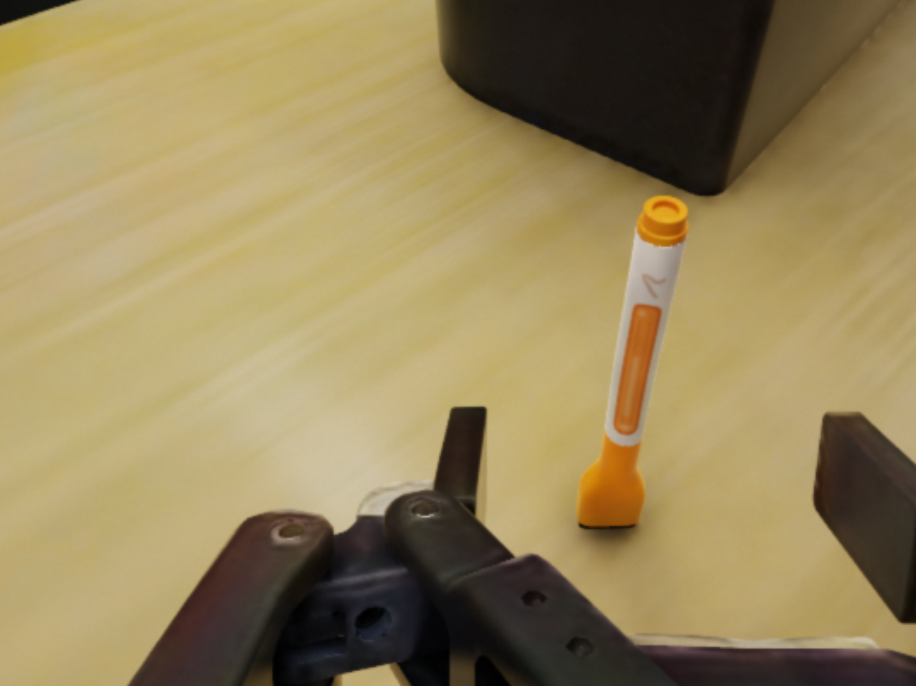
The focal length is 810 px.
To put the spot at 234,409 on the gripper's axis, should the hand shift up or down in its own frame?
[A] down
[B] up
[A] down
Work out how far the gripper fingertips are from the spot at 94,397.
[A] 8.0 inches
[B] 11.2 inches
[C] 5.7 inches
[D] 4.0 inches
[A] 8.0 inches
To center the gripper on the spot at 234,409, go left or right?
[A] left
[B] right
[A] left
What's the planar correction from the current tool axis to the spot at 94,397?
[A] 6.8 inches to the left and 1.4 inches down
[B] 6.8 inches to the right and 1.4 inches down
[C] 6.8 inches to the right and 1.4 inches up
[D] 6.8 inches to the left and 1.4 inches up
[A] 6.8 inches to the left and 1.4 inches down
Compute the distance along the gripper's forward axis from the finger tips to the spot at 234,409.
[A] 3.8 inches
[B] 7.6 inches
[A] 3.8 inches
